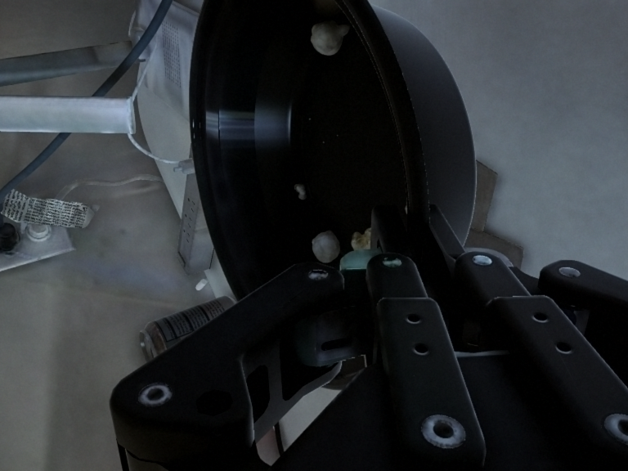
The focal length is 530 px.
d_depth(the power cable at (150, 34), the surface at (440, 82)): 301mm
the surface at (445, 396) range from camera: 80mm
the surface at (482, 181) or the surface at (316, 374) farther away: The surface at (482, 181)
farthest of the surface at (15, 350) and the surface at (519, 317): The surface at (15, 350)
depth reading for the surface at (133, 41): 665mm
measured distance the power cable at (150, 34) to the surface at (316, 374): 447mm
